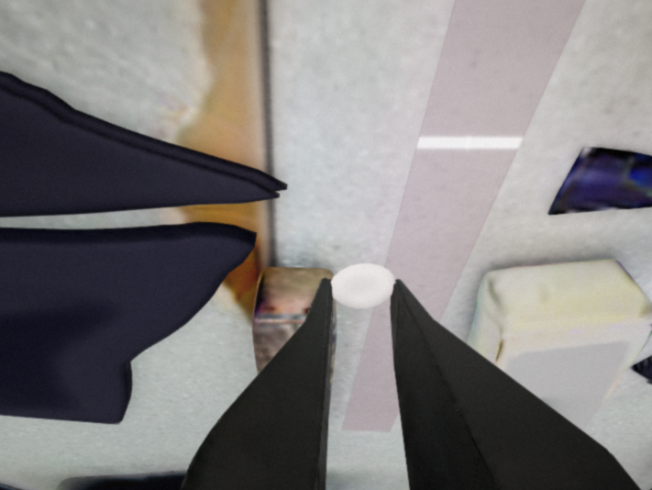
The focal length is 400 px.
**For the log: distance between the small white disc located at (378, 283) and the large navy cloth panel located at (27, 307)?**
24.8 cm

**I want to know how far the small dark cloth strip located at (584, 183) is from the point at (634, 154).**
2.4 cm

**what depth is the large navy cloth panel located at (27, 307) at**
25.6 cm

